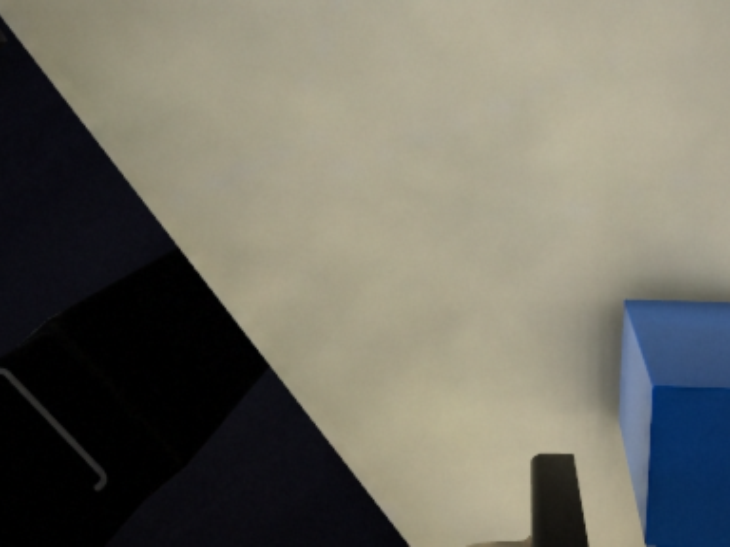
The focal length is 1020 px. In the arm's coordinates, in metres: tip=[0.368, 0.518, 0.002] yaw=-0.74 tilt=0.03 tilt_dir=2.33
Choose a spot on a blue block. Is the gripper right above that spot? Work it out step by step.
Blue block: pixel (698, 378)
Spot straight below the gripper: (698, 490)
Gap right in the image: about -0.001 m
Gap up in the image: about 0.018 m
Image right, in the arm's axes = (cos(yaw), sin(yaw)) = (cos(-0.74), sin(-0.74)) = (0.738, -0.674)
Image up, in the arm's axes = (-sin(yaw), cos(yaw)) = (0.674, 0.738)
Move = gap right * image right + gap up * image up = -0.001 * (0.738, -0.674) + 0.018 * (0.674, 0.738) = (0.011, 0.014) m
Goal = tip + move = (0.368, 0.518) + (0.011, 0.014) = (0.379, 0.532) m
Distance to move = sqrt(0.011^2 + 0.014^2) = 0.018 m
Lined up (within 0.02 m)? 0.018 < 0.02, so yes
